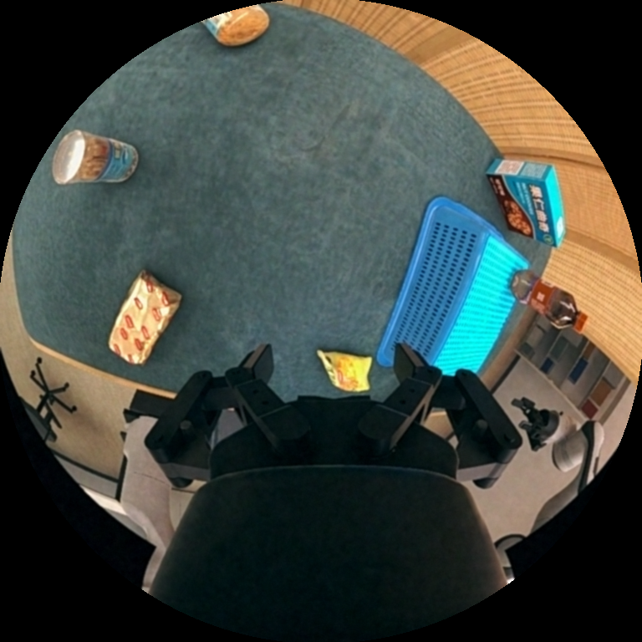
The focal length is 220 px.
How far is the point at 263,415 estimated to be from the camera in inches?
2.71

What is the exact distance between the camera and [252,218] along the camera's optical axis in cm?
25.6

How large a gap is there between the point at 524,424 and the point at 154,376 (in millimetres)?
840

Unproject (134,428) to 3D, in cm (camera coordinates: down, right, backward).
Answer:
(24.7, -42.9, -34.1)

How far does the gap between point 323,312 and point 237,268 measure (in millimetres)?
148

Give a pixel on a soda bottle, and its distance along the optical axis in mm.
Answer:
(527, 287), 252 mm

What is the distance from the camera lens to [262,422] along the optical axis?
0.07 m

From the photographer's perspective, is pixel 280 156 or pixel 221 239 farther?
pixel 221 239

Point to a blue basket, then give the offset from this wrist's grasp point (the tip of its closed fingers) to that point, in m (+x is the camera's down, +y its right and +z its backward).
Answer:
(469,348), offset (0.028, 0.267, -0.193)

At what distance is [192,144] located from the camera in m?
0.18

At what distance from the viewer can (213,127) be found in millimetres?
178

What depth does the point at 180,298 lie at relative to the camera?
10.70 inches

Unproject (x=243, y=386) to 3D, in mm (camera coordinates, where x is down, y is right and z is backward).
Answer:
(27, -32, -86)

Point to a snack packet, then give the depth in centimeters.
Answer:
(341, 375), 36.8 centimeters

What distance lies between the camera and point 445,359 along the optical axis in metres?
0.34

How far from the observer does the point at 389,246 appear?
32.2 cm

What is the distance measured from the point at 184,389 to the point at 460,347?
15.73 inches

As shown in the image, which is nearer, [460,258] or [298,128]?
[298,128]

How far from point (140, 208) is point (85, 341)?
0.936 ft

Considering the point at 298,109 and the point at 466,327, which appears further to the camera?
the point at 466,327

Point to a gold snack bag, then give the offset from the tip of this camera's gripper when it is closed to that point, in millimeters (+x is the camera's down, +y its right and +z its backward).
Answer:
(137, 342), offset (9, -286, -99)
